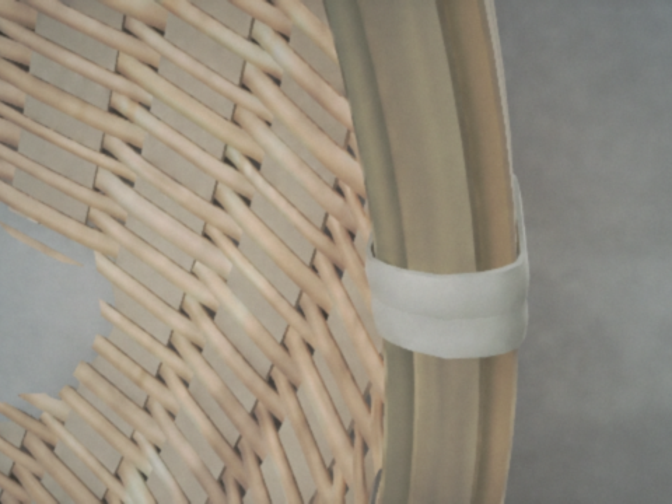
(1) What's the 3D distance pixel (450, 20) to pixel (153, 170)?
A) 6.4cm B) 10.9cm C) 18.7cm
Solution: B)
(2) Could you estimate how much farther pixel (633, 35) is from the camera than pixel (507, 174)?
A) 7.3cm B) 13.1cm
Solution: A)
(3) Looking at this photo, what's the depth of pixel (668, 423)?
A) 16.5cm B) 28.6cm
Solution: A)
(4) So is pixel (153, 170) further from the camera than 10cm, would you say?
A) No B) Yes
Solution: B)
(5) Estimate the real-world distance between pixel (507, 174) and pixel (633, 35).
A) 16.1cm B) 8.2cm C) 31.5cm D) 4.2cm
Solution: B)
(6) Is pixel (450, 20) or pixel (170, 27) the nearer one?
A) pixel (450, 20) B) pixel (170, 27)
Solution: A)
